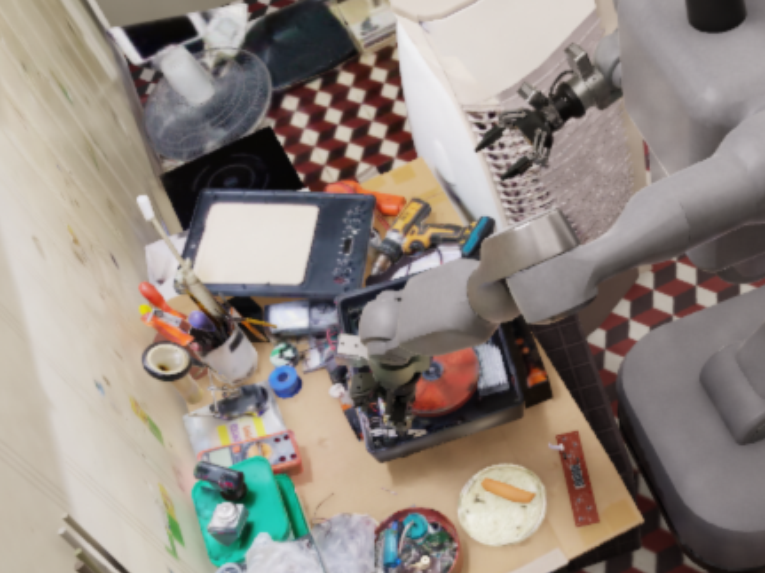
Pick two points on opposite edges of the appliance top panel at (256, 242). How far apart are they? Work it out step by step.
Actual size ≈ 36.9 cm
Edges: (186, 240), (369, 247)
Size in the image = sqrt((369 - 186)^2 + (247 - 240)^2) = 183 px
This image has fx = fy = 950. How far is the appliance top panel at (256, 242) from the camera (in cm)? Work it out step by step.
Distance from the camera = focal length * actual size / size in the image = 950 * 36.9 / 183 = 191.6 cm
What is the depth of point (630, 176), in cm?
230.3
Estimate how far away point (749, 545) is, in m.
1.909
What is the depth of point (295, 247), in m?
1.862
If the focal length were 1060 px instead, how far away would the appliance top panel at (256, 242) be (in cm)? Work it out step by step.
Distance from the camera = focal length * actual size / size in the image = 1060 * 36.9 / 183 = 213.7 cm
